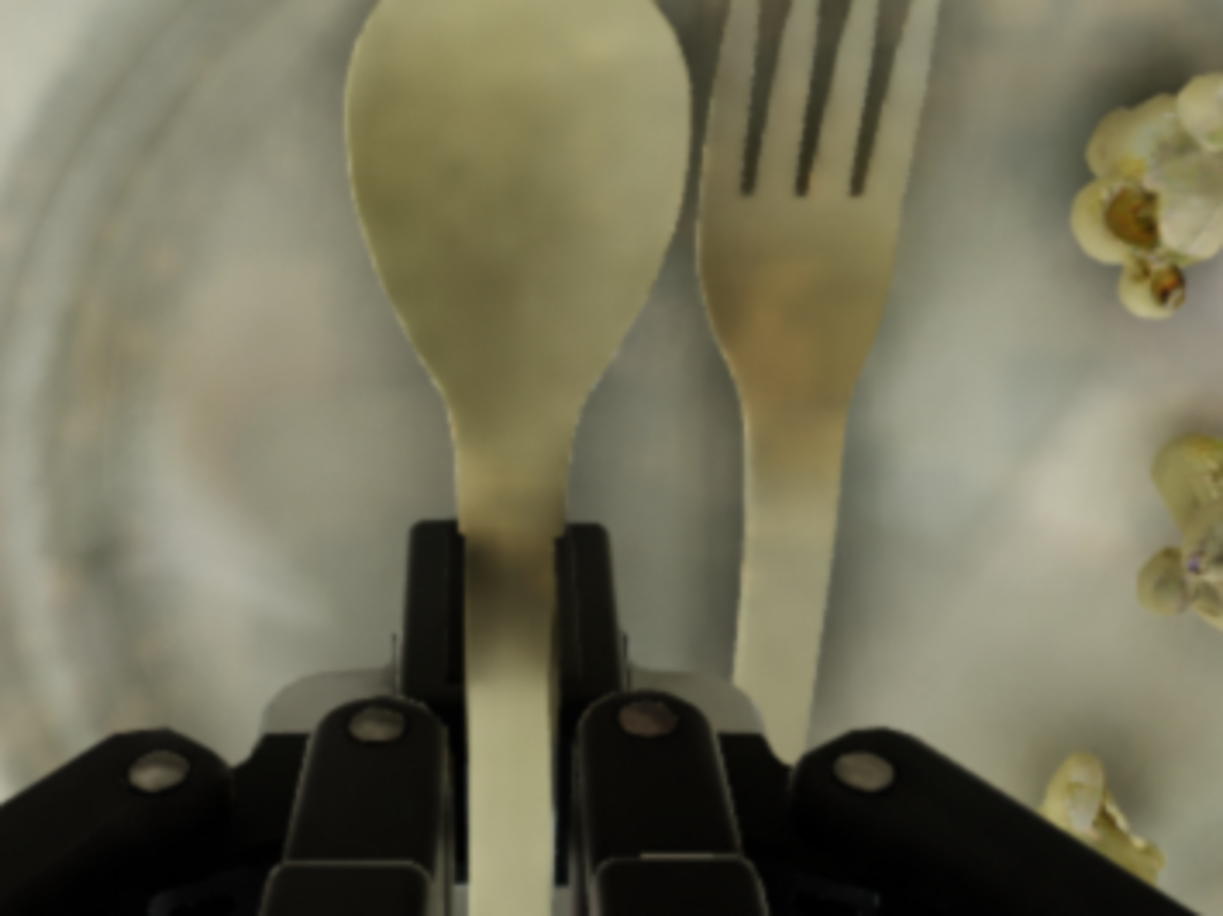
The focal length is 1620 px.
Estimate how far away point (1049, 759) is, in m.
0.221
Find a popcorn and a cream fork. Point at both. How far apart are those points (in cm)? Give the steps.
Popcorn: pixel (1142, 201), depth ≈ 17.9 cm
Cream fork: pixel (811, 321), depth ≈ 19.1 cm
Offset in the image plane ≈ 3.6 cm
Depth offset = 19.1 - 17.9 = 1.2 cm
Distance = √(offset in the image plane² + depth offset²) = √(3.6² + 1.2²) = 3.8 cm
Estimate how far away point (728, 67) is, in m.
0.175
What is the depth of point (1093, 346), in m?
0.198
